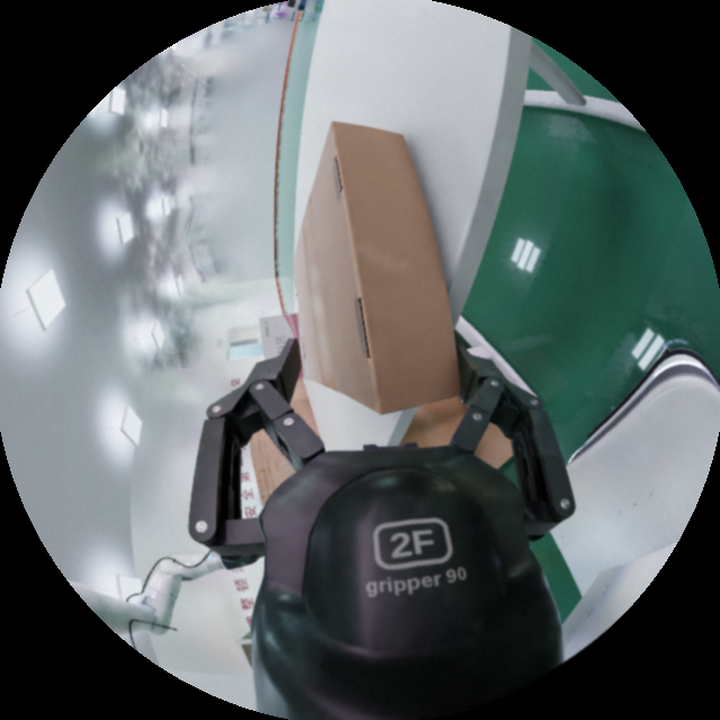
The point at (631, 381) appears at a camera distance of 35.9 cm.
The extra depth of the small cardboard box located at (395, 338) over the point at (330, 479) is 5.2 cm.
The point at (439, 99) is at a depth of 8.7 cm.
The camera's distance to the point at (466, 443) comes out to 7.8 cm.
The distance from the camera to the point at (185, 574) is 41.5 cm.
The point at (388, 474) and the small cardboard box located at (395, 338) are 6.9 cm apart.
